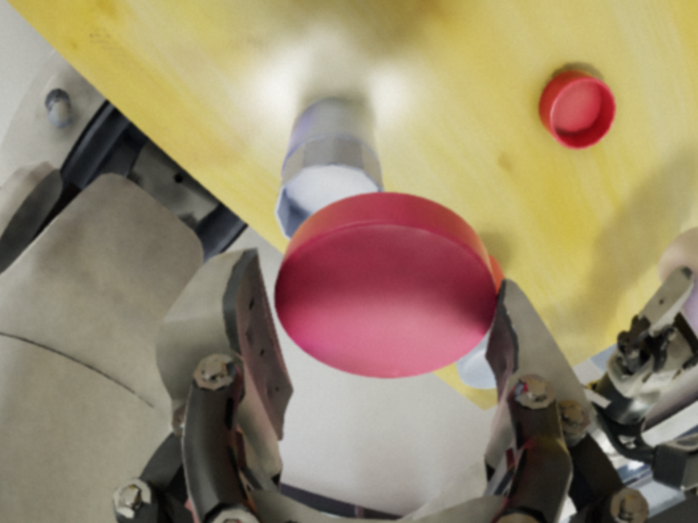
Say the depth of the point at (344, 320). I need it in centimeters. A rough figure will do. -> It's roughly 12 cm from the lens.
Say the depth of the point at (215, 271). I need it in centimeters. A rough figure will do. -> It's roughly 9 cm from the lens.
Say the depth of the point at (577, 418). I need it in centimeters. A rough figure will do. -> It's roughly 7 cm from the lens.
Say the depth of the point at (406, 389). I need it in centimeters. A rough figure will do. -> It's roughly 165 cm from the lens.
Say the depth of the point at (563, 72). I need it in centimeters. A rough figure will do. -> It's roughly 23 cm from the lens.
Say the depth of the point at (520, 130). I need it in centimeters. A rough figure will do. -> It's roughly 26 cm from the lens.
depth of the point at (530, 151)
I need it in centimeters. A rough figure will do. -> Looks like 27 cm.
